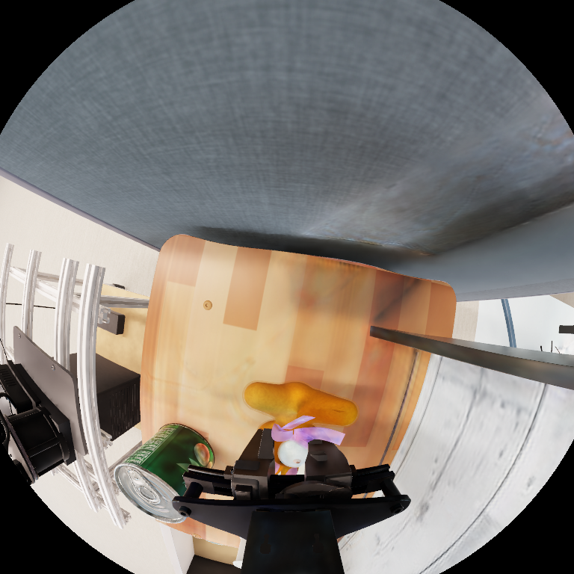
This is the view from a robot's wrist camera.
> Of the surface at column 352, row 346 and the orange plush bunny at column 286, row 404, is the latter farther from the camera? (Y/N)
N.
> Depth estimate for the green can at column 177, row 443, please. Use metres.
0.139
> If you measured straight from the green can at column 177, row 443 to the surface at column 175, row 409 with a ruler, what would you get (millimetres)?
38
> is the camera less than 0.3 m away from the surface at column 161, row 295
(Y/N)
Y.
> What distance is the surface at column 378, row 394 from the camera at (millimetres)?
170
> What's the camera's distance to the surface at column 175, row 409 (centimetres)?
17.1
